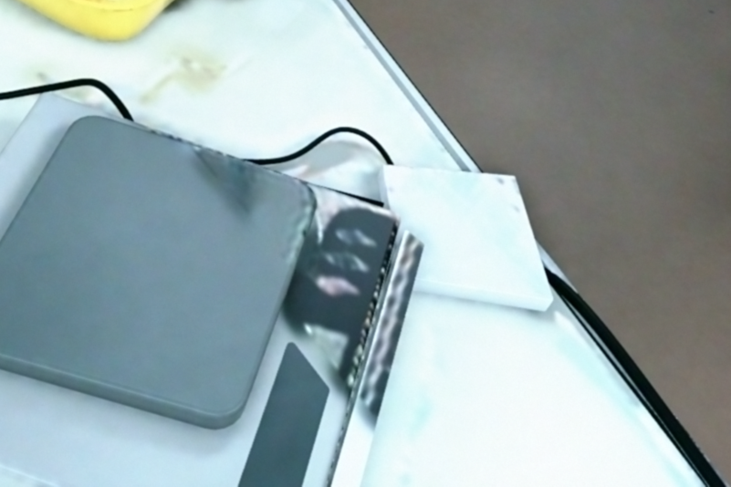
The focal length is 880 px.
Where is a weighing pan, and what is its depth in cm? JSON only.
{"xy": [180, 264], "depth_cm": 35.3}
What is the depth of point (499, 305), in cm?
41.8
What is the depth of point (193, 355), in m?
0.326
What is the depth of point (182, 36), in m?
0.516
